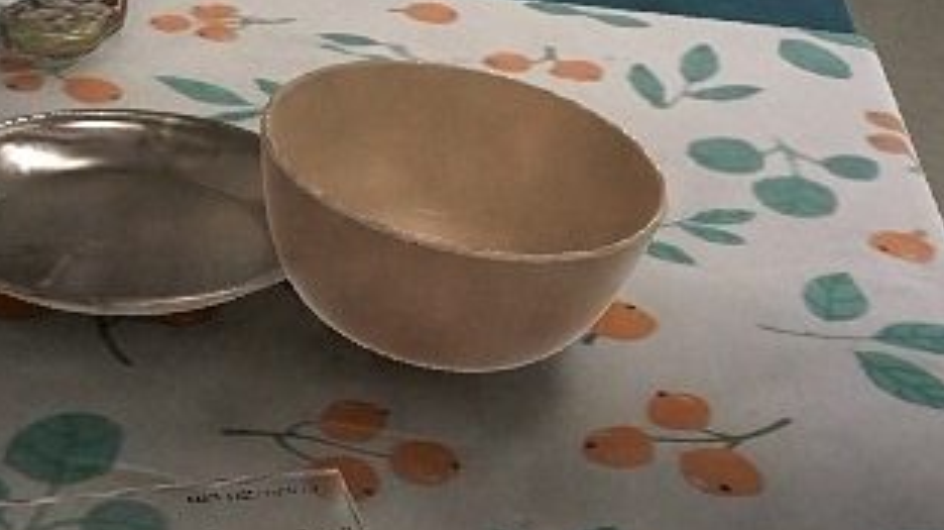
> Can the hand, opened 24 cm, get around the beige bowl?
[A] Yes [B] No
[A]
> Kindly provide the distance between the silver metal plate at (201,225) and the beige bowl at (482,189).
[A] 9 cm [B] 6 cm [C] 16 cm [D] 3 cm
[A]
